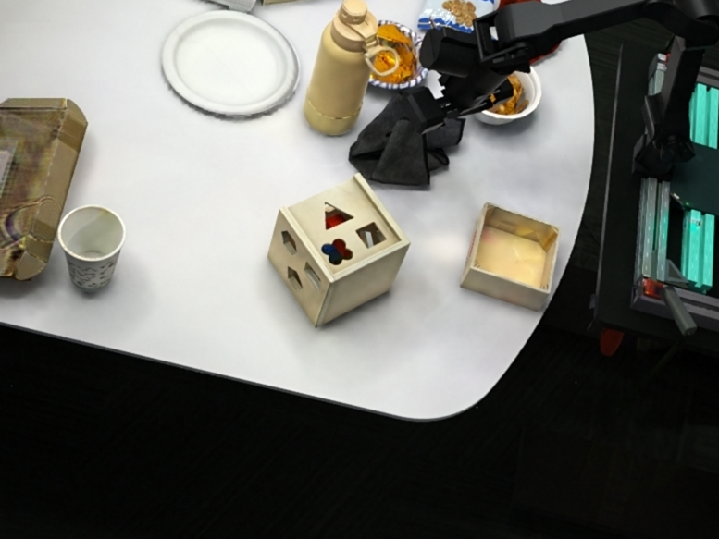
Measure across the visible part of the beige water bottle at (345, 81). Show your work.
True span: about 8.9 cm
Edge pixels: (311, 73), (366, 87)
Apparent span = sqrt((366 - 311)^2 + (87 - 73)^2) = 57 px
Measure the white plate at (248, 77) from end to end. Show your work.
True span: about 22.4 cm
Edge pixels: (162, 63), (299, 63)
Apparent span = 299 - 162 = 137 px
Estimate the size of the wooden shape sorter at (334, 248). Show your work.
True span: about 19.3 cm
Edge pixels: (285, 282), (388, 212)
Apparent span = sqrt((388 - 285)^2 + (282 - 212)^2) = 125 px
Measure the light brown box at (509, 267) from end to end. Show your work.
True span: about 14.4 cm
Edge pixels: (499, 299), (526, 214)
Apparent span = sqrt((526 - 499)^2 + (299 - 214)^2) = 89 px
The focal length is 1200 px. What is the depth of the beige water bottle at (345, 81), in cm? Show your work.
Depth = focal length * true span / apparent span = 1200 * 8.9 / 57 = 187.4 cm
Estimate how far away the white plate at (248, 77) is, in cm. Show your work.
Depth = focal length * true span / apparent span = 1200 * 22.4 / 137 = 196.2 cm
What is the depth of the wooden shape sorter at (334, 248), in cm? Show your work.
Depth = focal length * true span / apparent span = 1200 * 19.3 / 125 = 185.3 cm
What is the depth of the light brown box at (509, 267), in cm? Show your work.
Depth = focal length * true span / apparent span = 1200 * 14.4 / 89 = 194.2 cm
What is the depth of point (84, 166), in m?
1.832
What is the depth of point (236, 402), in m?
2.485
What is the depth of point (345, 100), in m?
1.909
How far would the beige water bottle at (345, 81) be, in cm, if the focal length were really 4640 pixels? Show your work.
Depth = focal length * true span / apparent span = 4640 * 8.9 / 57 = 724.5 cm
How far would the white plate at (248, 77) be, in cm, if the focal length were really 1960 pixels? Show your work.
Depth = focal length * true span / apparent span = 1960 * 22.4 / 137 = 320.5 cm
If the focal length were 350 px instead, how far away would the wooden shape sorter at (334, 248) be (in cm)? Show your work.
Depth = focal length * true span / apparent span = 350 * 19.3 / 125 = 54.0 cm
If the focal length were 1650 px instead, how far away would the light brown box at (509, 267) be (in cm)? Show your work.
Depth = focal length * true span / apparent span = 1650 * 14.4 / 89 = 267.0 cm
